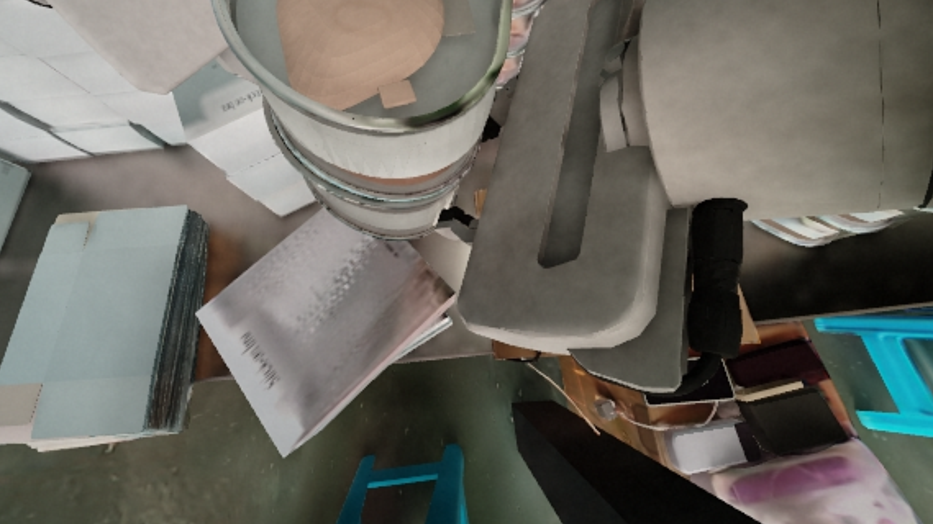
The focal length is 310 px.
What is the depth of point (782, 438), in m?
0.551
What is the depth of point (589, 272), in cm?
10.0
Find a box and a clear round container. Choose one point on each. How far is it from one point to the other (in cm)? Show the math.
Box: at (314, 323), depth ~ 24.7 cm
Clear round container: at (415, 213), depth ~ 17.9 cm
Gap across the image ~ 11.8 cm
Depth gap = 24.7 - 17.9 = 6.8 cm
Total distance = sqrt(gap across the image**2 + depth gap**2) = sqrt(11.8**2 + 6.8**2) = 13.6 cm
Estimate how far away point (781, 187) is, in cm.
8.2
